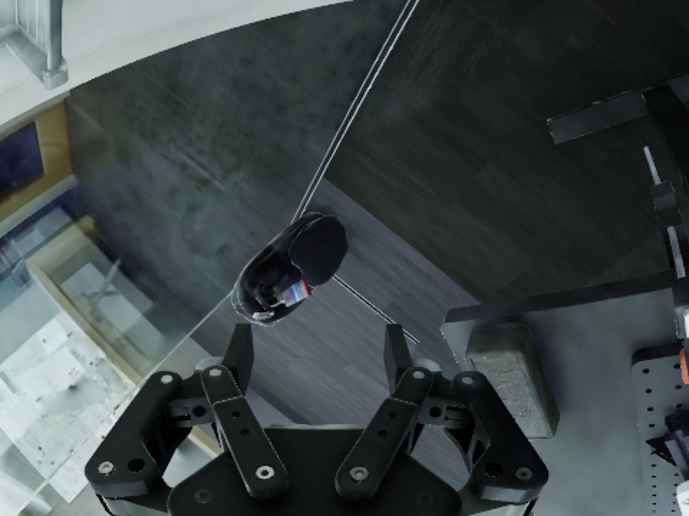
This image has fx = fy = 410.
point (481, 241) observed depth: 1.423 meters.
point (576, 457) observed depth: 0.357 meters.
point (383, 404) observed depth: 0.129 meters.
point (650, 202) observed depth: 1.003 meters.
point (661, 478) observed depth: 0.292 meters.
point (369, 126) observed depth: 1.370 meters.
